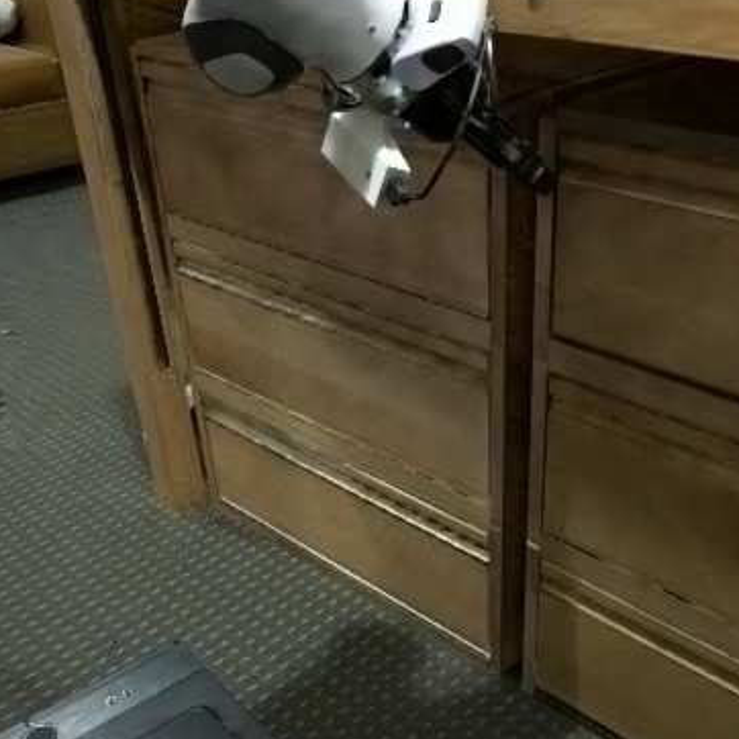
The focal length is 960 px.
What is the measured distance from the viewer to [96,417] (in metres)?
2.04

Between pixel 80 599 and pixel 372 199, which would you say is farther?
pixel 80 599

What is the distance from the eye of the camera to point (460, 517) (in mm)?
1229

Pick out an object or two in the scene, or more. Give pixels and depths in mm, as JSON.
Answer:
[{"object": "drawer", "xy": [303, 339], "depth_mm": 1329}]

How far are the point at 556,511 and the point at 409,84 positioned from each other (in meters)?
0.54

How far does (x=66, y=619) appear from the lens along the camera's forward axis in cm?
146.4

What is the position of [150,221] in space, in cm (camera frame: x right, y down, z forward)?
(-32.4, -21.7, 150.1)

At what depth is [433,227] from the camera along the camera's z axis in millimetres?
1068

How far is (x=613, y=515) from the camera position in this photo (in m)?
1.02

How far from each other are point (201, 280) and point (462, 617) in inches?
24.62

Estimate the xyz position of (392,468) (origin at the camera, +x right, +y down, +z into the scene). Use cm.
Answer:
(3.3, 13.5, 128.5)

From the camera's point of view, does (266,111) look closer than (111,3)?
Yes

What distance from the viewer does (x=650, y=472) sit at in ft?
3.15

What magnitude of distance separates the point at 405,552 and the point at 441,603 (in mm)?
89

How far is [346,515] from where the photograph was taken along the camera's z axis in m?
1.42

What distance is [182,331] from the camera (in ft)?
5.12

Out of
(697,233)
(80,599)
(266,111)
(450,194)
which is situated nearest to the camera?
(697,233)

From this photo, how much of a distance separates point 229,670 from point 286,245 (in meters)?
0.59
